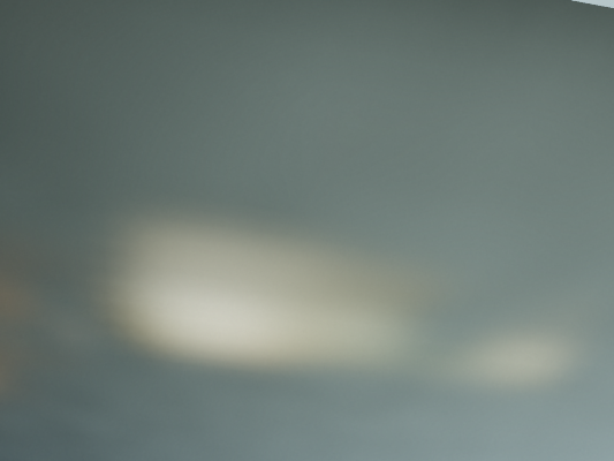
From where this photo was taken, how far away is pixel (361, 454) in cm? 123.2 centimetres.
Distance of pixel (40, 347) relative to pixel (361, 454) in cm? 63.5 centimetres.
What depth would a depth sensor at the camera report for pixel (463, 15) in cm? 61.9 centimetres.
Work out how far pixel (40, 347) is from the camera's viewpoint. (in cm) 100.6 centimetres.
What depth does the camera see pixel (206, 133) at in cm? 71.5 centimetres.
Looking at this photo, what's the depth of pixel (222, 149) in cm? 73.1 centimetres.
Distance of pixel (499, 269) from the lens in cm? 86.5 centimetres.
